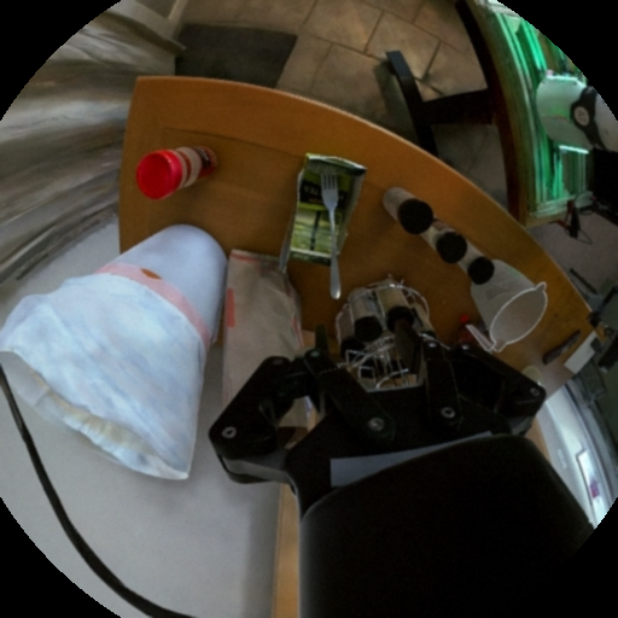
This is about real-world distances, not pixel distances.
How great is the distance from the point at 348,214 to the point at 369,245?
0.091 metres

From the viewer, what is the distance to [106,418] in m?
0.114

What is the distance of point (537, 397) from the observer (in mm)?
67

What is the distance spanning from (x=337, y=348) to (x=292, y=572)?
0.407 m

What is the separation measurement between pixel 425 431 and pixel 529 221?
0.672 meters

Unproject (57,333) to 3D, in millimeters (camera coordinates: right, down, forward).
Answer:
(-175, 17, 109)

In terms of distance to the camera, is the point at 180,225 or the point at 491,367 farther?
the point at 180,225

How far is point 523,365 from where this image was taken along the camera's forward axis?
23.91 inches

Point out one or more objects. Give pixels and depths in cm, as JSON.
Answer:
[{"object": "spice jar", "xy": [366, 326], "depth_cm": 35.5}, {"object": "translucent measuring jug", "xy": [506, 290], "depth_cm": 31.8}, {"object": "white bucket", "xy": [128, 368], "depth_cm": 15.0}, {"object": "green black box", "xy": [303, 229], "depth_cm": 32.8}]

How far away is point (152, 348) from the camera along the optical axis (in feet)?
0.604

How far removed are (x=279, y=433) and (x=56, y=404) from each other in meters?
0.320

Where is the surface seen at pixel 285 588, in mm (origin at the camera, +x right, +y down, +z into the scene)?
(-29, 342, 164)

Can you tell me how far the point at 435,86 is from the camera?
29.30 inches

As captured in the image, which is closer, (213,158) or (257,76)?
(213,158)

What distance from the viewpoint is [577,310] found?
0.460 meters

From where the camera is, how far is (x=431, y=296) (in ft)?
1.467

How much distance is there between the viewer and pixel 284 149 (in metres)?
0.296

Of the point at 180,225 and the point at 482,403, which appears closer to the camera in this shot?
the point at 482,403
